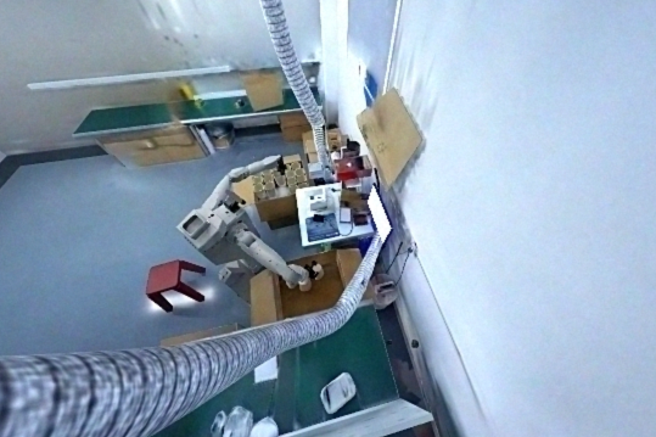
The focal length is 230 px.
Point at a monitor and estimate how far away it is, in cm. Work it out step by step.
Location: (379, 207)
Edges: (371, 189), (388, 237)
Span in pixels = sqrt((388 - 371)^2 + (237 - 189)^2) = 51 px
True span ≈ 42.8 cm
Depth = focal length * true span / span in pixels = 230 * 42.8 / 51 = 193.0 cm
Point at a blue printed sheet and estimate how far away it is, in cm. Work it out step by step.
Location: (321, 234)
Edges: (306, 230), (337, 224)
Span in pixels = sqrt((337 - 306)^2 + (230 - 224)^2) = 32 px
True span ≈ 28.4 cm
Depth = focal length * true span / span in pixels = 230 * 28.4 / 32 = 204.1 cm
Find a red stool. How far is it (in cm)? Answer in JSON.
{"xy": [157, 280], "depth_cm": 215.8}
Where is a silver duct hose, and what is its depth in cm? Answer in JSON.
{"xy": [290, 57], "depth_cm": 137.4}
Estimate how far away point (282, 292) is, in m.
2.169
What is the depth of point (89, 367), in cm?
23.4
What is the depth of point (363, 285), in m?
1.641
